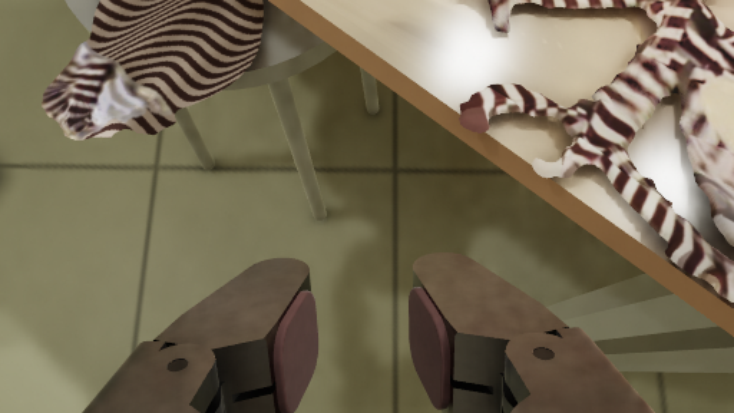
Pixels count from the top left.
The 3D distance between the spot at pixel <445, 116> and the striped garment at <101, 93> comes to 0.320 m.
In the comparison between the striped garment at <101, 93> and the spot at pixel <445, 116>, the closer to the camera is the spot at pixel <445, 116>.
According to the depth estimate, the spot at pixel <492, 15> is 0.296 m from the camera.
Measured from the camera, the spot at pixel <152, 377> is 0.130 m away.
